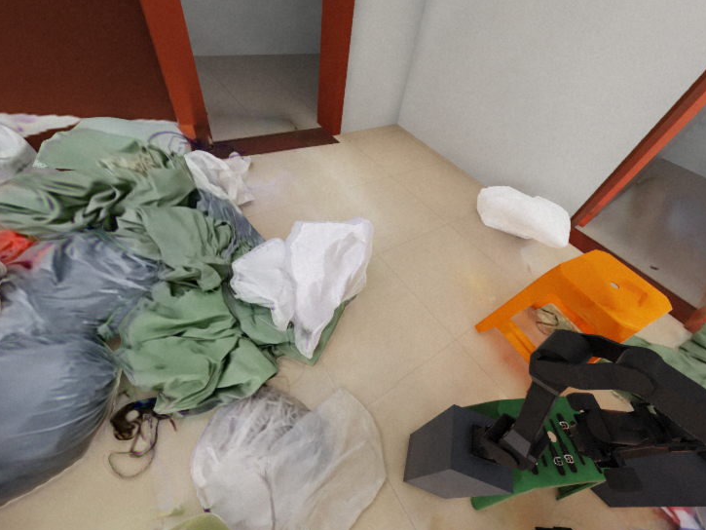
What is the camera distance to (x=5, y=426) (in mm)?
724

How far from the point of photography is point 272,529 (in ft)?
2.553

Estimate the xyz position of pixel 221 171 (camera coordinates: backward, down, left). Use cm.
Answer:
(-147.9, -48.9, 69.0)

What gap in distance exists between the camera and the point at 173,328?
100.9cm

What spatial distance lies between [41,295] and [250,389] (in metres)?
0.812

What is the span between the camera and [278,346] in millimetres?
1104

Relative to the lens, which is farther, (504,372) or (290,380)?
(504,372)

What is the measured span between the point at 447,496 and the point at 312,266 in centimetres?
84.3

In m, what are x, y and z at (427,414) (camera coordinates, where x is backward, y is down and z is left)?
(-1.066, 0.558, -0.276)

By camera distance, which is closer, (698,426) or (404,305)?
(698,426)

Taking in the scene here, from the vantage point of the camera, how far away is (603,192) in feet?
5.617

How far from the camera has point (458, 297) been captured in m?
1.449

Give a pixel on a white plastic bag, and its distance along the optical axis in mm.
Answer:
(327, 258), 1041 mm

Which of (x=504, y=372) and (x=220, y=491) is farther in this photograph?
(x=504, y=372)

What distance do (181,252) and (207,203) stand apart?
370mm

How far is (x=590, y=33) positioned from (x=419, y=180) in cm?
112.9

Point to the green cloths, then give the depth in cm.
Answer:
(199, 242), 119.5 cm

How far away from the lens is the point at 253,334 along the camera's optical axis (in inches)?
42.38

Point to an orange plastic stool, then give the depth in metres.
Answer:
[604,307], 0.896 metres

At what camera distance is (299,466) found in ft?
2.811
